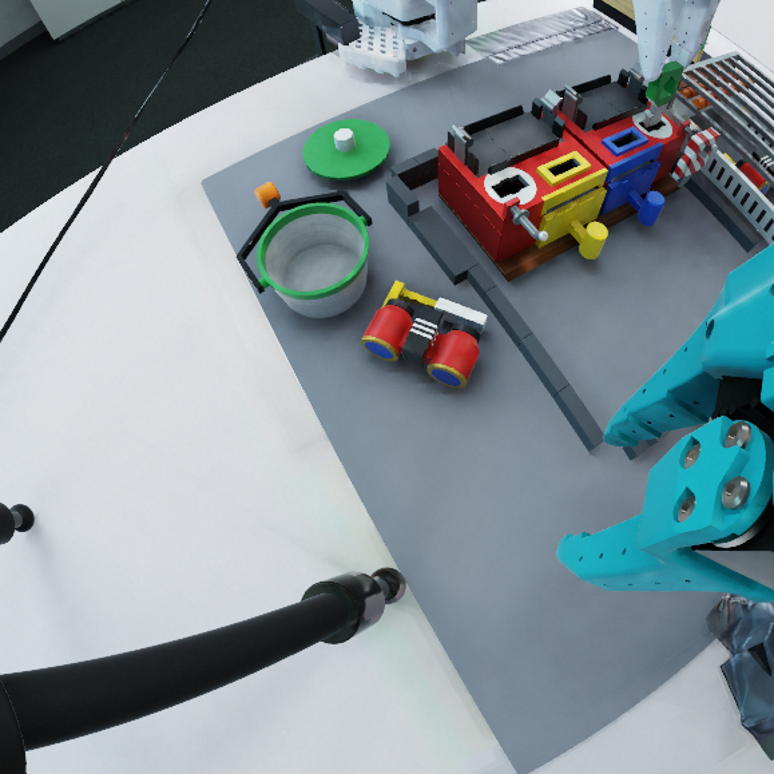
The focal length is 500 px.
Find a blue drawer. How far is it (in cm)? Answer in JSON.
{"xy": [636, 182], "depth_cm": 24.7}
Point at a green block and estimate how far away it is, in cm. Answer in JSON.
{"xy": [667, 84], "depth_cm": 22.0}
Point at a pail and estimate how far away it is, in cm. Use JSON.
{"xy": [316, 249], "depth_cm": 28.2}
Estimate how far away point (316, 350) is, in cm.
25.9
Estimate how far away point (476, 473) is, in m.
0.217
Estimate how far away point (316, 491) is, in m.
0.228
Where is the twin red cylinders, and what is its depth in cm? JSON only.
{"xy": [396, 334], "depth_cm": 23.3}
